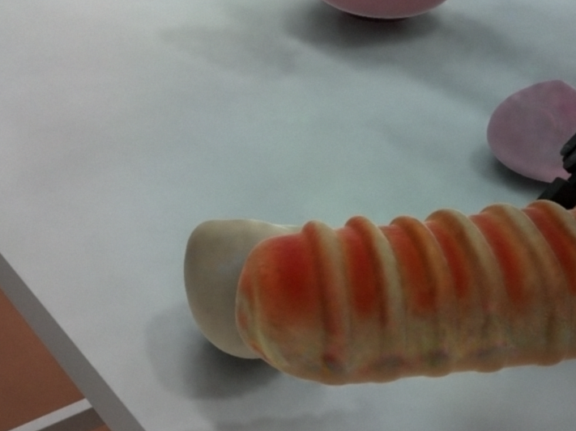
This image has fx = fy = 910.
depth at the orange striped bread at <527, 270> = 271 millimetres
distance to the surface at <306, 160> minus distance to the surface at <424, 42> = -163 millimetres
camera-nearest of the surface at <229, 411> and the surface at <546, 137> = the surface at <229, 411>
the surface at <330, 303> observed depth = 258 millimetres
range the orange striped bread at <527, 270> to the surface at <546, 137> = 231 millimetres
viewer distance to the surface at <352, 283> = 263 millimetres
